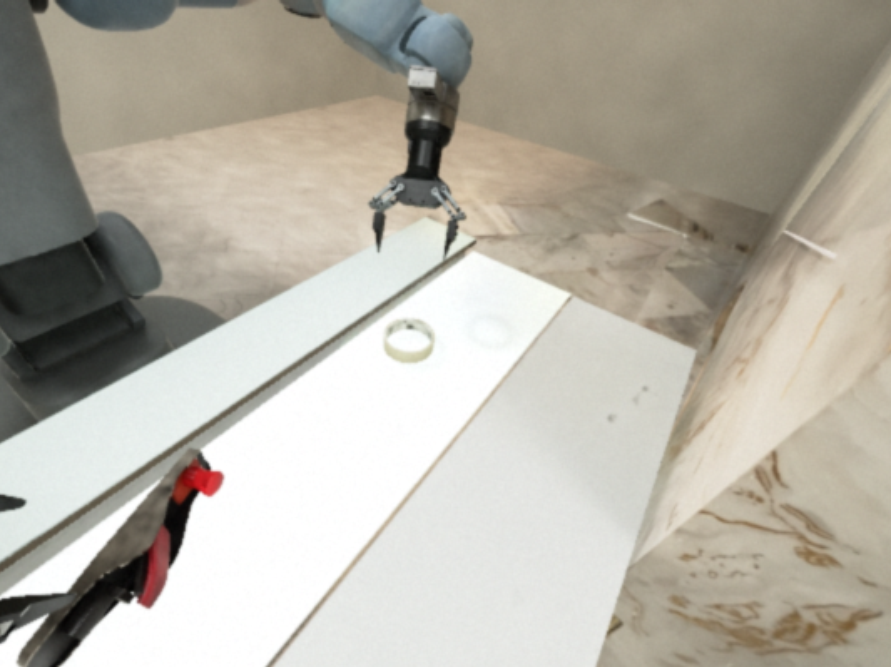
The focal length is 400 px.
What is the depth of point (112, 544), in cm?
36.9
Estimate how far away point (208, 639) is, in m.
0.369
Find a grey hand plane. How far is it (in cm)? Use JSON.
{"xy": [137, 542], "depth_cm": 37.1}
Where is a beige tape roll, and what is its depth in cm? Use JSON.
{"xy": [418, 353], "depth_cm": 63.3}
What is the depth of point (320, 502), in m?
0.470
